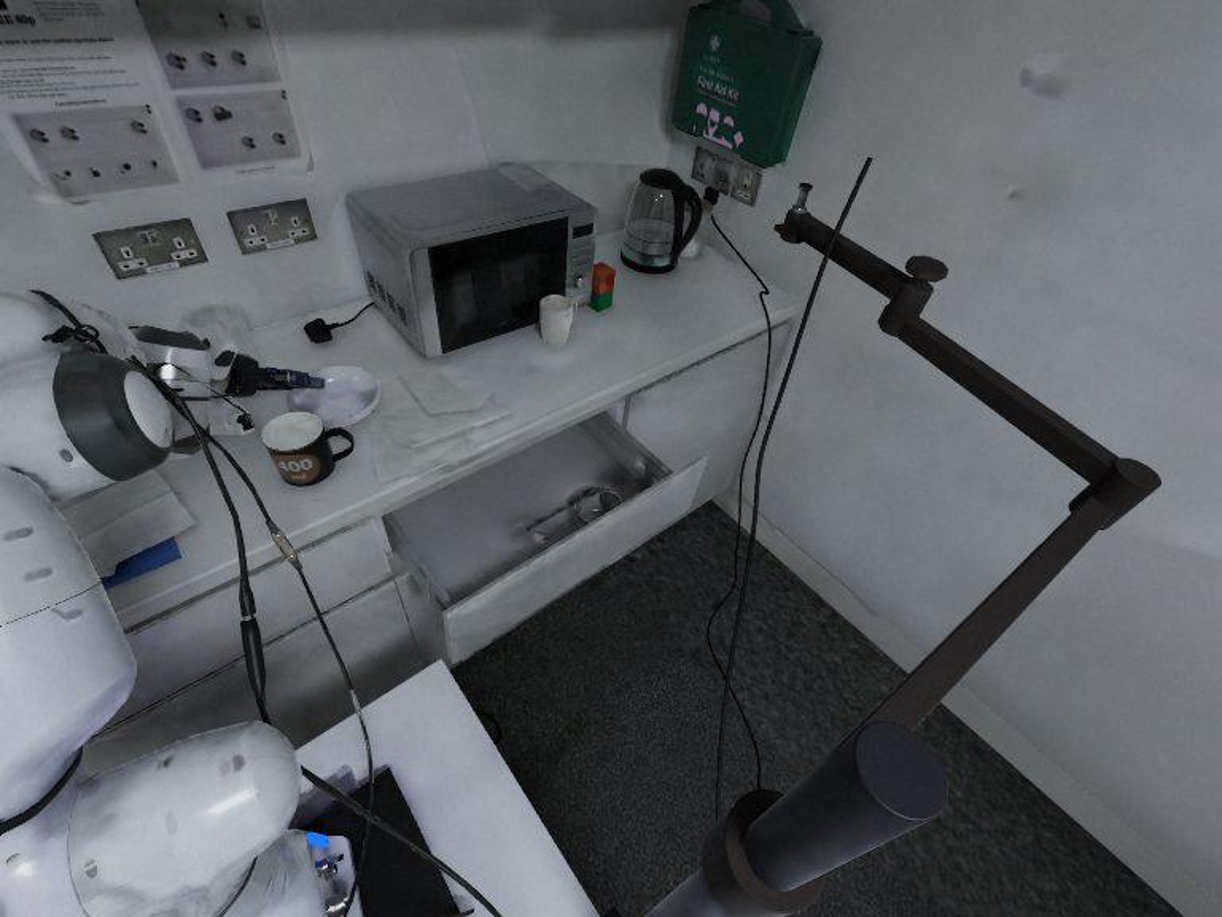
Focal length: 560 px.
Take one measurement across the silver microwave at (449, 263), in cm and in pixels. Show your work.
Actual span: about 51.3 cm
Opposite edges: (364, 278), (594, 240)
Apparent span = sqrt((594 - 364)^2 + (278 - 240)^2) = 233 px
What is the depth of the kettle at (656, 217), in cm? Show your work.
Actual span: about 19.4 cm
Opposite edges: (628, 208), (696, 231)
Apparent span = sqrt((696 - 628)^2 + (231 - 208)^2) = 72 px
Distance = focal length * actual span / apparent span = 560 * 19.4 / 72 = 150.9 cm
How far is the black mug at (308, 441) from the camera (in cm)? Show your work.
Actual span: about 12.0 cm
Opposite edges: (293, 412), (327, 477)
Apparent span = sqrt((327 - 293)^2 + (477 - 412)^2) = 73 px
Distance = focal length * actual span / apparent span = 560 * 12.0 / 73 = 92.1 cm
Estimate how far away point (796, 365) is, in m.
1.63
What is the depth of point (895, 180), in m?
1.23
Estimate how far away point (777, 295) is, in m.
1.55
